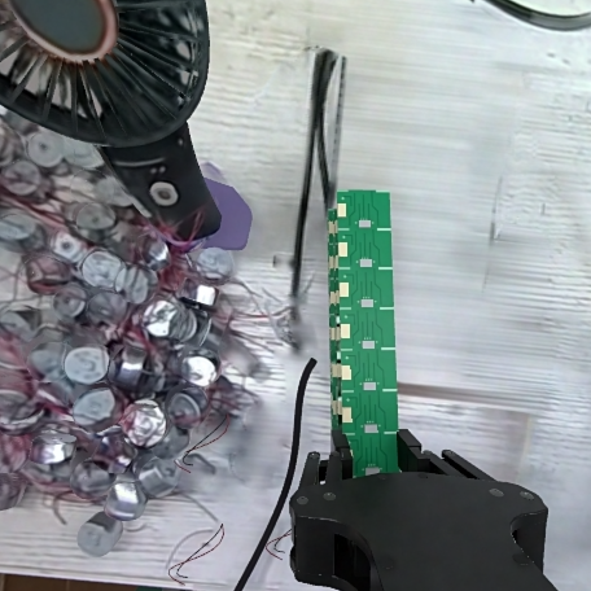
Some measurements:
The photo places the circuit board strip @ [377, 433] at a depth of eighteen centimetres.
Compared with point [328, 574], the loose grey motor @ [128, 508] is farther from the lens by nine centimetres.
For point [408, 451] versus point [380, 314], closer to the camera is point [408, 451].
Point [424, 547] and point [436, 485] differ in depth, and the closer of them is point [424, 547].
The photo places point [524, 532] at a depth of ten centimetres.
Measured in 3D, the distance from the loose grey motor @ [128, 508] to the circuit board strip @ [377, 433] is sixteen centimetres.
From the viewpoint of this photo, point [163, 68] is thirteen centimetres away.
Taking depth into account, point [424, 547] and point [328, 574] are four centimetres apart.
